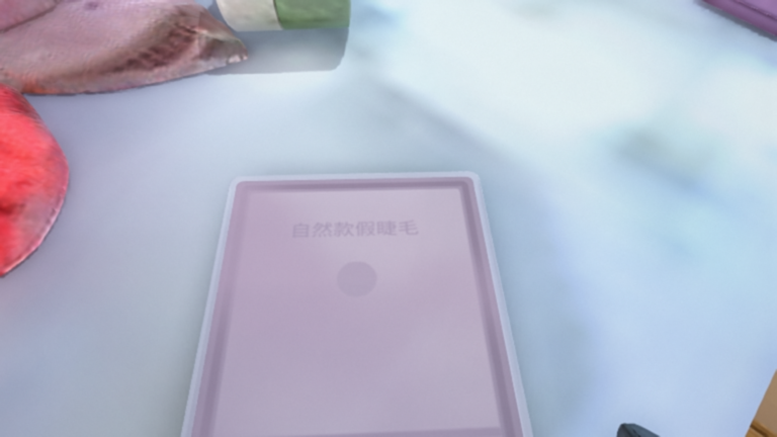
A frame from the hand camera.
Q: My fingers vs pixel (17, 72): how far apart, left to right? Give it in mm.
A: 127 left
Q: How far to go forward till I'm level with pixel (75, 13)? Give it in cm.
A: 14.6
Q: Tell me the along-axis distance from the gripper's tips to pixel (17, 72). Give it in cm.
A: 12.3
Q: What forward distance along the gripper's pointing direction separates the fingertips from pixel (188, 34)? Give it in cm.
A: 13.9
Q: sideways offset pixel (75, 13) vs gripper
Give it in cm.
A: 11.5 left
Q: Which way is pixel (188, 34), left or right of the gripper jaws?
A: left
